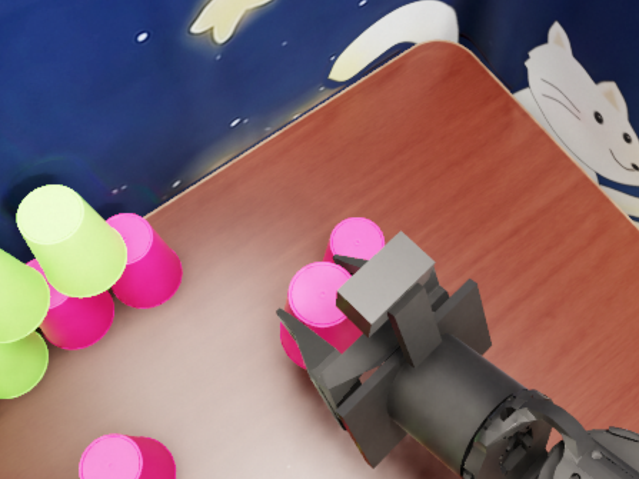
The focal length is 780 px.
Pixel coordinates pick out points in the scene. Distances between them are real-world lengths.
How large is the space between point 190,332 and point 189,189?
131 millimetres

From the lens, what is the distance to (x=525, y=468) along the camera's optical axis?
406 millimetres

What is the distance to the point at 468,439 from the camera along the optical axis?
0.375m

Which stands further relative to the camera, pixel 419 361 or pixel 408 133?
pixel 408 133

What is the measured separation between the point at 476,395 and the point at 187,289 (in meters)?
0.344

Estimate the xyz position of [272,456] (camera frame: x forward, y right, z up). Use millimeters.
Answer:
(618, -37, -170)

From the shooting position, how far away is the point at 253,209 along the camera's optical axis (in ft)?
2.285

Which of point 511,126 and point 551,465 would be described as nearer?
point 551,465

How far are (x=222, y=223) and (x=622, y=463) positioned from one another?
43.3 centimetres

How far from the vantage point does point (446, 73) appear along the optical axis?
2.462 ft

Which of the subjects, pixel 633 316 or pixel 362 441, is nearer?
pixel 362 441

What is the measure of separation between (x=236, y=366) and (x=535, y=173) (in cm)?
32.0

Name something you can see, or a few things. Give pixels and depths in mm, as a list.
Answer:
- pink cup (115, 473): 534 mm

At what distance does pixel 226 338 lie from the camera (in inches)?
25.73

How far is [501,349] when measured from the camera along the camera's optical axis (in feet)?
2.132

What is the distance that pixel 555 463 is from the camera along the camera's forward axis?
0.348 meters

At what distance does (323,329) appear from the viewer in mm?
471

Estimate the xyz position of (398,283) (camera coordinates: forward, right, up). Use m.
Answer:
(0.353, 0.036, -0.020)
